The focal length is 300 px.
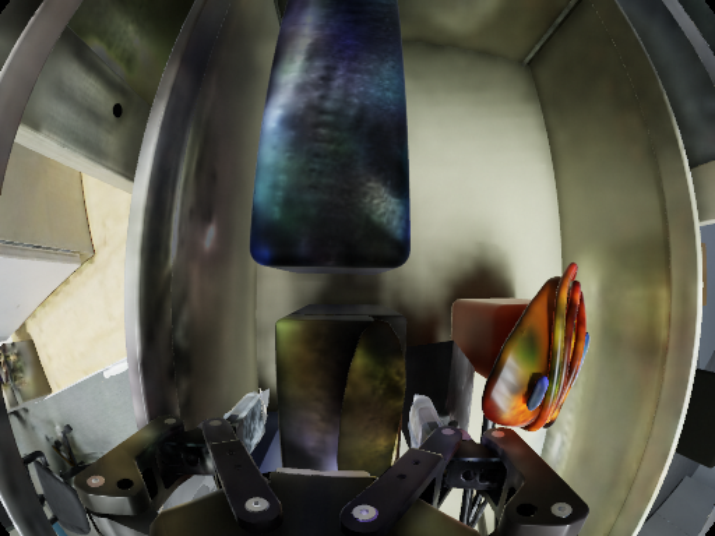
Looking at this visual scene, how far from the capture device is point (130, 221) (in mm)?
98

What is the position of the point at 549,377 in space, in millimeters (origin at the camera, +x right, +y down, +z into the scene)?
(99, 56, 126)

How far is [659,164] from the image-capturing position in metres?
0.136

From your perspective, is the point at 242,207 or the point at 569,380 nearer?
the point at 569,380

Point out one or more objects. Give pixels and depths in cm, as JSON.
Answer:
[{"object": "dark case", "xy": [319, 183], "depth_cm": 15.2}]

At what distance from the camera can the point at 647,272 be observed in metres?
0.160

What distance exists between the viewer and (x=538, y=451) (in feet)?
0.877

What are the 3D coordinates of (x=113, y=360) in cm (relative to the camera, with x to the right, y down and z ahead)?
(-42.2, 16.1, 38.7)

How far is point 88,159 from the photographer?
0.255 feet

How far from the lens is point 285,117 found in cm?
15.3

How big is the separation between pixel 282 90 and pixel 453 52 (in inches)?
10.32

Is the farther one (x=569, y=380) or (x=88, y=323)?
(x=88, y=323)

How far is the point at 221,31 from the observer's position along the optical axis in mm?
135

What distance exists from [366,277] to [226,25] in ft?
0.762

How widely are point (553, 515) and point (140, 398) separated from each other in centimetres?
14.7

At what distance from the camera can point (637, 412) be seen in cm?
14.9

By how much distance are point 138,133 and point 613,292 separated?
1.156 ft

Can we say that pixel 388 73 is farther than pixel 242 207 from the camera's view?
No
